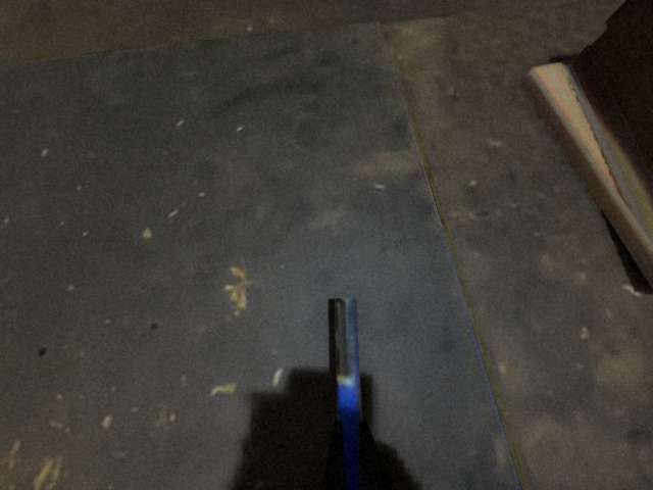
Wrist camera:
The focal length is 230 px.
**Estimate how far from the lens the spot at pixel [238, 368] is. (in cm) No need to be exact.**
Roughly 12cm.

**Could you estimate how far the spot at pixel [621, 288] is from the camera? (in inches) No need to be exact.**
The camera is 5in from the spot at pixel [621, 288].

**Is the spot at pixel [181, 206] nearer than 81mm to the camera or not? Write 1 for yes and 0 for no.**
0

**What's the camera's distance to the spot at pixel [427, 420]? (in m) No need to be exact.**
The camera is 0.11m from the spot at pixel [427, 420].

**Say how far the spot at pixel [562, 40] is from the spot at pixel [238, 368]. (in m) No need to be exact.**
Roughly 0.34m.

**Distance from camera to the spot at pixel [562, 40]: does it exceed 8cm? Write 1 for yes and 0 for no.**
1

